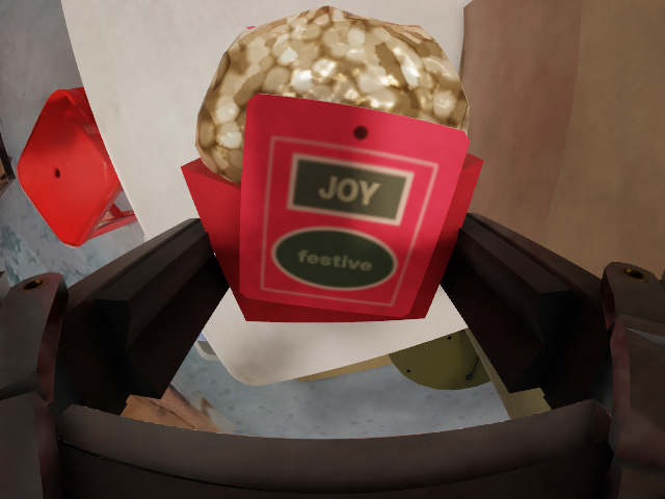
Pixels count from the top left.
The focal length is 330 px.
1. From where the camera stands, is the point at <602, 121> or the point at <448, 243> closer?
The point at <448, 243>
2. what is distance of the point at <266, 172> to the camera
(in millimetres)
Approx. 73 millimetres
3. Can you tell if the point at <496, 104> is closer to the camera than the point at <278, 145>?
No
